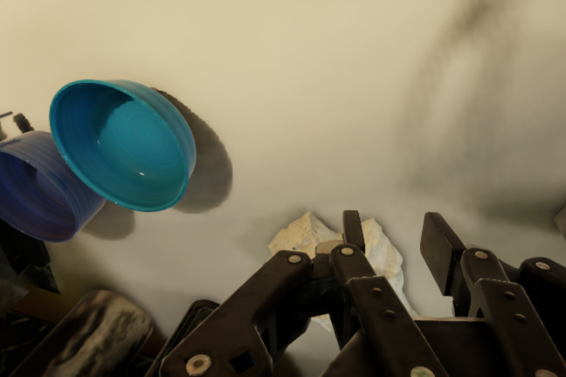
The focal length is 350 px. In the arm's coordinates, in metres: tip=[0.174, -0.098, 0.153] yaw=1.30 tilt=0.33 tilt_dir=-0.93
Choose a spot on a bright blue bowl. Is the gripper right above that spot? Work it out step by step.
Bright blue bowl: at (142, 175)
Going straight down, the gripper lands at: (396, 129)
Gap right in the image ~ -0.226 m
Gap up in the image ~ -0.074 m
Image right, in the arm's axes = (cos(yaw), sin(yaw)) = (cos(1.30), sin(1.30)) = (0.267, 0.964)
Image up, in the arm's axes = (-sin(yaw), cos(yaw)) = (-0.964, 0.267)
Move = gap right * image right + gap up * image up = -0.226 * (0.267, 0.964) + (-0.074) * (-0.964, 0.267) = (0.011, -0.238) m
New position = tip + move = (0.174, -0.098) + (0.011, -0.238) = (0.185, -0.336) m
Distance to move = sqrt(0.011**2 + (-0.238)**2) = 0.238 m
Lined up (within 0.02 m)? 0.238 >= 0.02, so no
